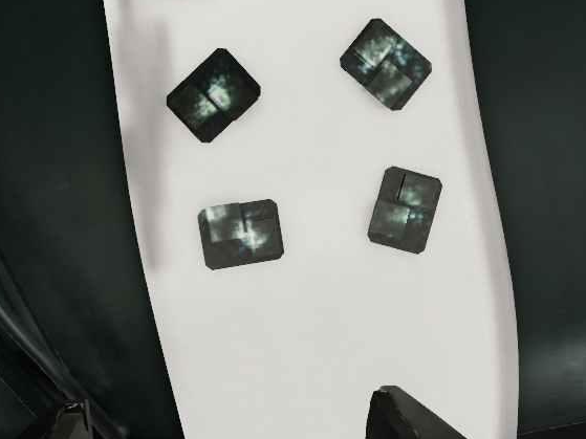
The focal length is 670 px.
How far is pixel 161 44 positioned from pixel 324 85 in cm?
4.2

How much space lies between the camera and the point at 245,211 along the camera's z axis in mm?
170

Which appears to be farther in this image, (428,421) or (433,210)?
(433,210)

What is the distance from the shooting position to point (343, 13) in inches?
6.79

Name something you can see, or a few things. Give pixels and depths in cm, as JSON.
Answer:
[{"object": "white paper sheet", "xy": [293, 397], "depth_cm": 17.5}]

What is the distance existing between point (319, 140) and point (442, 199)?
3.6 centimetres

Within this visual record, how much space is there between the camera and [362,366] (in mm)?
178

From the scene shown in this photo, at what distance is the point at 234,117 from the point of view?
0.166 meters

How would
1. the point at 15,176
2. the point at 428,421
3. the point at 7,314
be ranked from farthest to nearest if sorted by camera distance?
the point at 15,176, the point at 7,314, the point at 428,421

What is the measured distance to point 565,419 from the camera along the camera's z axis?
19.1 cm

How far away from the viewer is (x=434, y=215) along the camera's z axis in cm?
17.7

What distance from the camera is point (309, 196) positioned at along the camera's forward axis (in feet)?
0.569

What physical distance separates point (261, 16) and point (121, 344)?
9.1cm

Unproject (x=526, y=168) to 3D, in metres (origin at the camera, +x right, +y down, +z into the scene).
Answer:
(0.063, -0.014, 0.186)

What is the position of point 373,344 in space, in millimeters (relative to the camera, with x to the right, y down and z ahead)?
(21, 33, 178)

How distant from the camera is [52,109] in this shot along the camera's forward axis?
0.166 meters

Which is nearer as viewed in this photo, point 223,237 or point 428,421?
point 428,421
